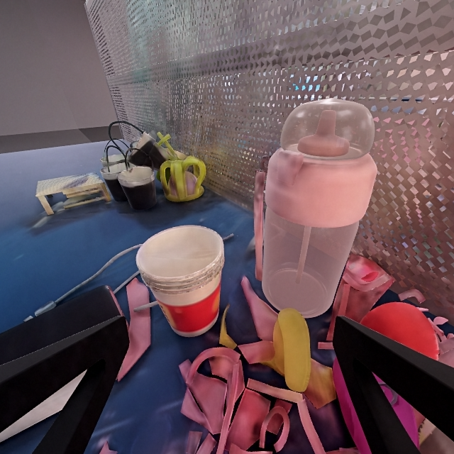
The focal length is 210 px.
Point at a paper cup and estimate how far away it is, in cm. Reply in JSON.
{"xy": [197, 252], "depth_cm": 22.8}
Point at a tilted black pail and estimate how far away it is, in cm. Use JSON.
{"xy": [156, 151], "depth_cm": 44.5}
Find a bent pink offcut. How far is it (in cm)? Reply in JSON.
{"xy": [138, 295], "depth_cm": 25.3}
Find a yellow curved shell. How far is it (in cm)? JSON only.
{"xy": [298, 358], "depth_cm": 15.8}
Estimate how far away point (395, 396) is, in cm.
13.0
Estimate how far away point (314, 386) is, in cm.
17.4
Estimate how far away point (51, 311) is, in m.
0.210
